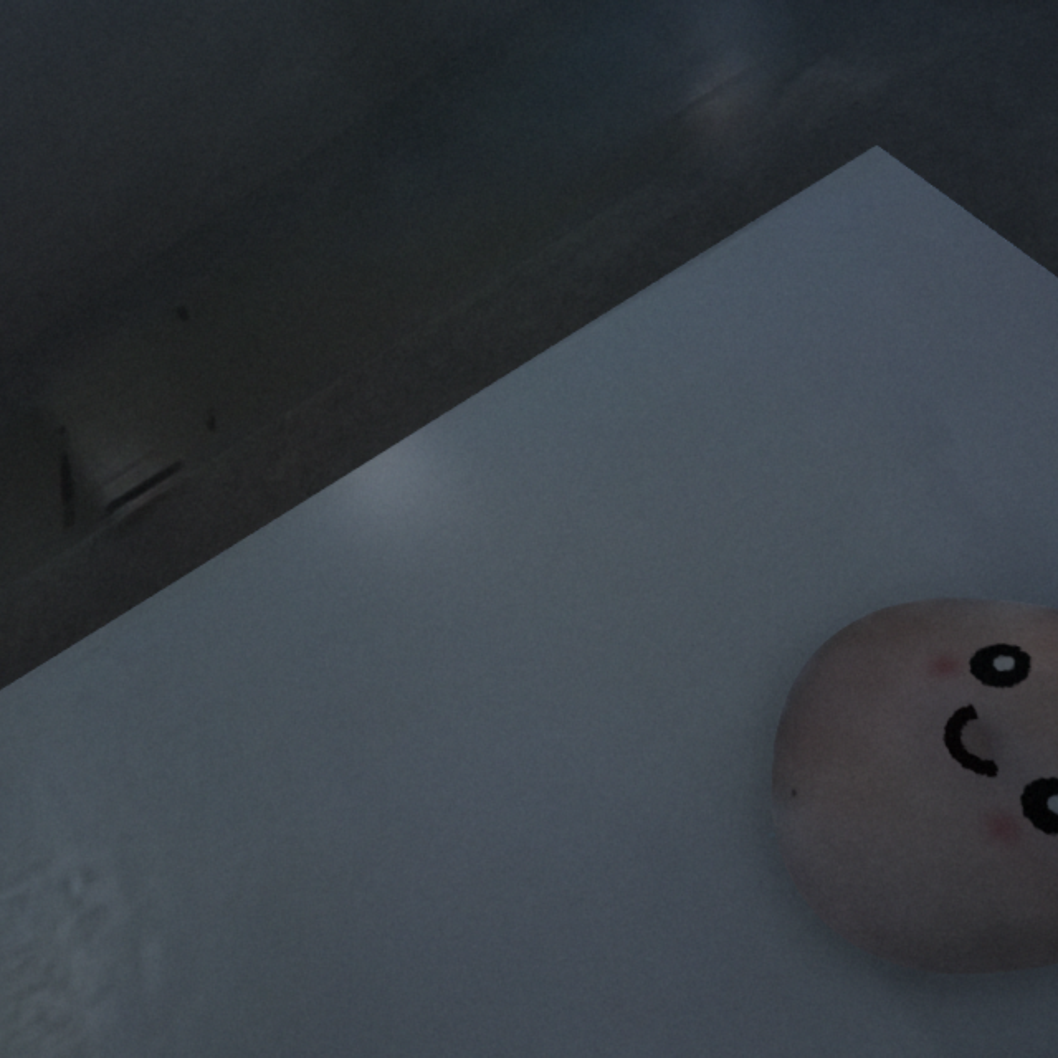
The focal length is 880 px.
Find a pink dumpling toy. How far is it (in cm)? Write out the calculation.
Pixel: (1010, 733)
Edge pixels: (976, 973), (1002, 600)
Span in pixels = sqrt((1002 - 976)**2 + (973 - 600)**2) = 374 px
Actual span ~ 8.3 cm
Depth = focal length * actual span / span in pixels = 880 * 8.3 / 374 = 19.5 cm
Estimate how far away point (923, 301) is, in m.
0.33
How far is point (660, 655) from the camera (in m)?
0.30
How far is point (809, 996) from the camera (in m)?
0.24
